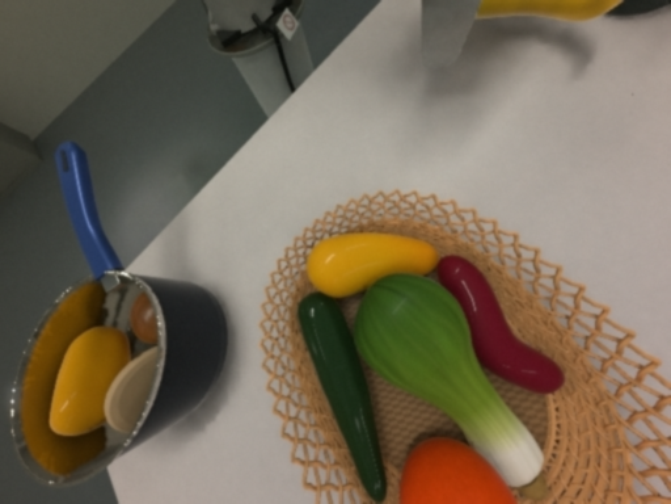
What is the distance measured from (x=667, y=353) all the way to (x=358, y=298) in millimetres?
254

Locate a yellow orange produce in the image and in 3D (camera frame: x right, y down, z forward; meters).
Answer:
[341, 274], at (0.005, 0.020, 0.172)

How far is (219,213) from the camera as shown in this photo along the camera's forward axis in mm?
295

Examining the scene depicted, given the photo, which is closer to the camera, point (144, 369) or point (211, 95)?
point (144, 369)

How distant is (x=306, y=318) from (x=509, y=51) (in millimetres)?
419

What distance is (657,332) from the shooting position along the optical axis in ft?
0.54

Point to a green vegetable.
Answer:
[446, 366]

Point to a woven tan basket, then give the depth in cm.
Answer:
(543, 432), 16.1 cm

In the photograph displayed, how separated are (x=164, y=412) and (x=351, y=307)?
189 millimetres

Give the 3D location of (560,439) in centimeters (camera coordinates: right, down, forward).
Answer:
(17.9, 14.9, 15.6)

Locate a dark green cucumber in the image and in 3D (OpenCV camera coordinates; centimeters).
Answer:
(328, 335), at (-0.6, 7.4, 17.5)

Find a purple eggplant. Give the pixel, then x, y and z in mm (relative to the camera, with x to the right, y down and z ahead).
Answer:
[461, 281], at (109, 26, 170)

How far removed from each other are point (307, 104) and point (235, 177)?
6.41 inches

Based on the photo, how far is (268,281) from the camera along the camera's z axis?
0.824ft

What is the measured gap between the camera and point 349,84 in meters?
0.30

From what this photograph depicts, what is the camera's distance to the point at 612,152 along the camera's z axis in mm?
203

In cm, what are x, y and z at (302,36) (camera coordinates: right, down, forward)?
(-7.9, -51.1, 46.5)

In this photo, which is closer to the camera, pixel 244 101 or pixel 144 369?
pixel 144 369

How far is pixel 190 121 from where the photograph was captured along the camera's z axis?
1.56m

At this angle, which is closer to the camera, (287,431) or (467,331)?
(467,331)

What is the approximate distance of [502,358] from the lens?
0.15 meters

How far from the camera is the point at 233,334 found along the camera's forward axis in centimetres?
24.4
